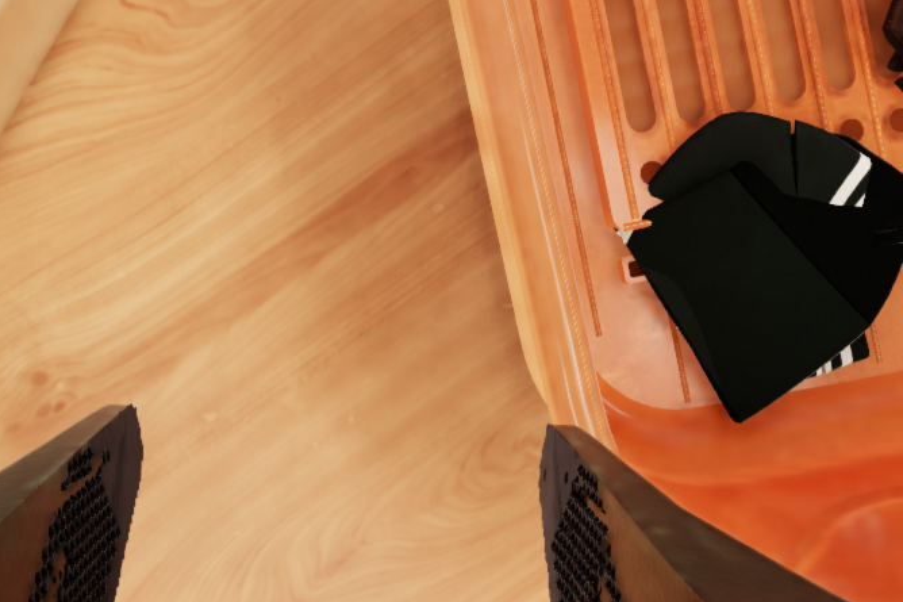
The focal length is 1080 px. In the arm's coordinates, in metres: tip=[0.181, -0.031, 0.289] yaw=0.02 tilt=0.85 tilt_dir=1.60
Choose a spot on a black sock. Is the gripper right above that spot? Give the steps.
Black sock: at (742, 190)
Going straight down, the gripper lands at: (358, 335)
Error right in the picture ≈ 0.118 m
Error up in the picture ≈ 0.051 m
Picture right, in the arm's axes = (cos(yaw), sin(yaw)) = (cos(0.02), sin(0.02)) = (1.000, 0.020)
Picture up, in the arm's axes = (-sin(yaw), cos(yaw)) = (-0.020, 1.000)
Move = error right · picture right + error up · picture up = 0.118 · (1.000, 0.020) + 0.051 · (-0.020, 1.000) = (0.117, 0.053) m
Goal = tip + move = (0.181, -0.031) + (0.117, 0.053) = (0.298, 0.022) m
Length of the move = √(0.117² + 0.053²) = 0.128 m
Lined up (within 0.02 m)? 0.128 ≥ 0.02, so no
